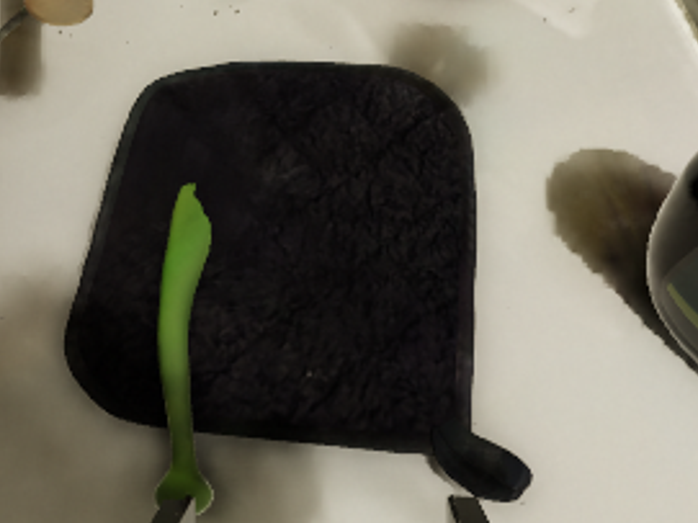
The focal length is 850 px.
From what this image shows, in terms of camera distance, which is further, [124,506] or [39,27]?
[39,27]

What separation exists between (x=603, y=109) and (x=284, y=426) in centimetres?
18.9

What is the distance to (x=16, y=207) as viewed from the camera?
37.0 centimetres

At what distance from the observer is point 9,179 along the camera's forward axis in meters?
0.38

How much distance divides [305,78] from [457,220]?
0.307 ft

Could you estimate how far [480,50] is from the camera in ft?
1.25

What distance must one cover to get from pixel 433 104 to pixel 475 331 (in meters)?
0.10

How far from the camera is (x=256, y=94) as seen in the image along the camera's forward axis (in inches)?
14.29

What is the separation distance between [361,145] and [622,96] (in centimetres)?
11.7

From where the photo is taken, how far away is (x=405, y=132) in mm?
348

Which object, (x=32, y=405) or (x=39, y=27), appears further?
(x=39, y=27)

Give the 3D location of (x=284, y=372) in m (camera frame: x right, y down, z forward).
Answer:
(-0.023, 0.039, 0.312)

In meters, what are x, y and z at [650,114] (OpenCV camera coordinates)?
(0.129, -0.063, 0.360)

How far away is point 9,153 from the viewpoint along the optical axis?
0.38m

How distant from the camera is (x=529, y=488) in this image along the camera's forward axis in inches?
12.05

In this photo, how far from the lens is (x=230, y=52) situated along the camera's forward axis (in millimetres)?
395

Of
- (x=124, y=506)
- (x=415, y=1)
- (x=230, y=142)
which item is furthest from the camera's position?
(x=415, y=1)
